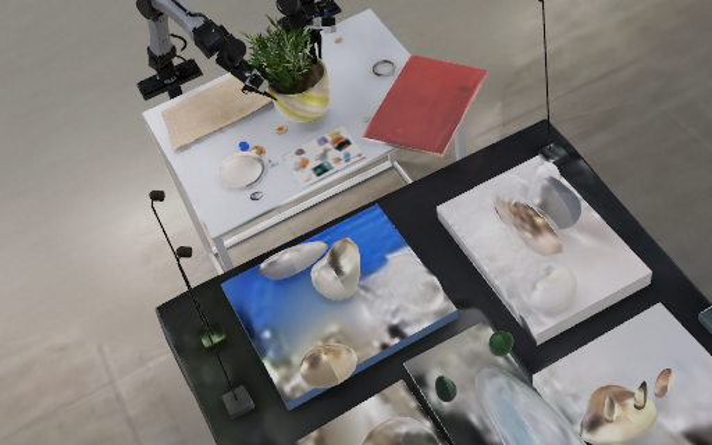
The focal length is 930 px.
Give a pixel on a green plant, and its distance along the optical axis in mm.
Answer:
(302, 92), 2674 mm

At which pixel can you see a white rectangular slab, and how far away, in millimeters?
(555, 253), 2276 millimeters

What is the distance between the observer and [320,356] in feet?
7.274

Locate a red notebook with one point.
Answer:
[405,117]

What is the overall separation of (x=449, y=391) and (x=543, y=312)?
0.318m

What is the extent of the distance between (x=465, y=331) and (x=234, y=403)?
599 millimetres

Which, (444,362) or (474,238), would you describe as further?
(474,238)

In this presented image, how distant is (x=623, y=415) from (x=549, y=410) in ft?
0.585

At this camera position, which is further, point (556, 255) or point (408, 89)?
point (408, 89)

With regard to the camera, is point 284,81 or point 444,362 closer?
point 444,362

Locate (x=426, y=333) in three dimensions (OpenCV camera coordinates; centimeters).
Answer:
(17.7, 27.8, 233.8)

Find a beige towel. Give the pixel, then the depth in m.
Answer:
[230, 100], 2.952 m

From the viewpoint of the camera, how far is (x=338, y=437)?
2186 mm

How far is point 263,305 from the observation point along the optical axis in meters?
2.439

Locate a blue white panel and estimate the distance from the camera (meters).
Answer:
(284, 305), 2.428 meters

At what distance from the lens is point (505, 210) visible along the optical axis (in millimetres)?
2380

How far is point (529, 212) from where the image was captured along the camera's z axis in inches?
91.22

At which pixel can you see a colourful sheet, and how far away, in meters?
(313, 160), 2.742 meters

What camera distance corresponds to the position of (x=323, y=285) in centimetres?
238.1

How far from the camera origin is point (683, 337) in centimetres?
218.1

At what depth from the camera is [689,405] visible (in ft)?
6.803

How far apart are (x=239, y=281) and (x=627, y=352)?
3.325 ft

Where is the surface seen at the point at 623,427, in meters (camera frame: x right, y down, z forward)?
(0.580, 0.445, 2.013)
